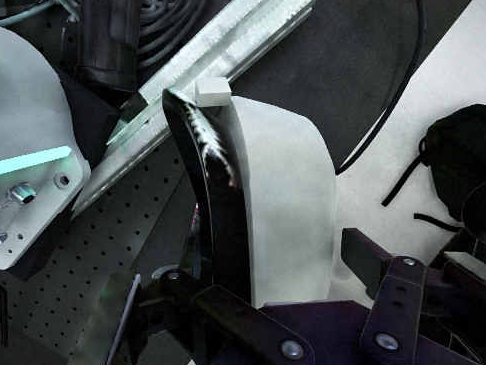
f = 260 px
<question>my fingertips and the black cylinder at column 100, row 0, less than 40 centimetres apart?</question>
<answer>yes</answer>
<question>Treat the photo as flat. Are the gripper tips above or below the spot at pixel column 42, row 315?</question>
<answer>above</answer>
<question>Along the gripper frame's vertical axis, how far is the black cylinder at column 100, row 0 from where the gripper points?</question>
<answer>16.7 centimetres up</answer>
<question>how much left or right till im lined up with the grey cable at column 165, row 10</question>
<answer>7.5 centimetres left</answer>
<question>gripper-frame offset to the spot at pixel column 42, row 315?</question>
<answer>27.6 centimetres left; 19.0 centimetres down; 15.5 centimetres forward</answer>
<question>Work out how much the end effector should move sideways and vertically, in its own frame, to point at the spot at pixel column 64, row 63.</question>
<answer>19.0 centimetres left; 13.1 centimetres up</answer>
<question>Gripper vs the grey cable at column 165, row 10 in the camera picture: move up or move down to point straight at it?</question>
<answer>up</answer>
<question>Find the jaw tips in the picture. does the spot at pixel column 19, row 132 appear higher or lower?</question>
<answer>higher</answer>
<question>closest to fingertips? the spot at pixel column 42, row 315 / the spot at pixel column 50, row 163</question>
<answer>the spot at pixel column 50, row 163</answer>
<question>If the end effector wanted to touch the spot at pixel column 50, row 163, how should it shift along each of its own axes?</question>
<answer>16.9 centimetres left; 3.9 centimetres up; 6.1 centimetres forward</answer>
